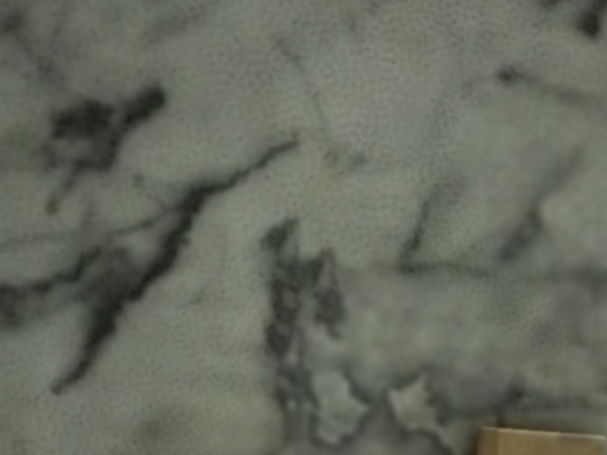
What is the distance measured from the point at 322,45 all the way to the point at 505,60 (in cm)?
4.5

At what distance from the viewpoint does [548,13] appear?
23.1cm

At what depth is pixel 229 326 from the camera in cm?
20.8

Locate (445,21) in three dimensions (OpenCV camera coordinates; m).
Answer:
(0.034, -0.050, 0.228)

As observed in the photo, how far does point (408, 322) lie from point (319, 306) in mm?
21

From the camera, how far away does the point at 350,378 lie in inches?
8.21

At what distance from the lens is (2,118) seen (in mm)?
212

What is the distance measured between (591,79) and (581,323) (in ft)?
0.197

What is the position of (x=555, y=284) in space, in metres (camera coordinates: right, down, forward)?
(0.060, 0.014, 0.218)

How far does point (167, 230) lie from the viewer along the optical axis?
21.1 cm

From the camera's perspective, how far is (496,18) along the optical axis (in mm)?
229

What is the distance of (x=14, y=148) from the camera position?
0.211m

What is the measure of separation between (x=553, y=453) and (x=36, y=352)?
11.5 centimetres

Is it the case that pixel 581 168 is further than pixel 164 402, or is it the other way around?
pixel 581 168

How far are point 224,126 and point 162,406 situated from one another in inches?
2.60

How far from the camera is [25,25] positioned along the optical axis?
0.216 metres

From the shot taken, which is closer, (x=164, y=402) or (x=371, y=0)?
(x=164, y=402)

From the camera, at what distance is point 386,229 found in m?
0.216

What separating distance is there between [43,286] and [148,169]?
1.41 inches

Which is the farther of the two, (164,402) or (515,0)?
(515,0)

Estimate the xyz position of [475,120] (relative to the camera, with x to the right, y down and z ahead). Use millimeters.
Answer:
(41, -26, 224)
